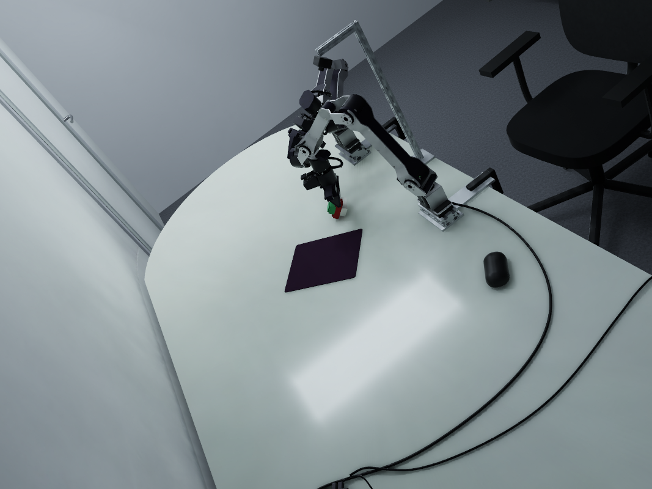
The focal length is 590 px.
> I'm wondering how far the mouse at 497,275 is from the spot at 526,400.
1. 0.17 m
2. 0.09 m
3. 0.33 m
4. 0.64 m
3. 0.33 m
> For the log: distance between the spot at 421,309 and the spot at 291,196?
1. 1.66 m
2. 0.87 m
2. 0.87 m
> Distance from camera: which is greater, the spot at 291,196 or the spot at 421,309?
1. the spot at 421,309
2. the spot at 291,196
2. the spot at 291,196
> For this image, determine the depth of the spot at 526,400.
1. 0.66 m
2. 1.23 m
2. 1.23 m
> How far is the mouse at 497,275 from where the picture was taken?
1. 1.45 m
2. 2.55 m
1. 1.45 m
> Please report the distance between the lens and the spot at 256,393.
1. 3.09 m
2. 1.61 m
2. 1.61 m
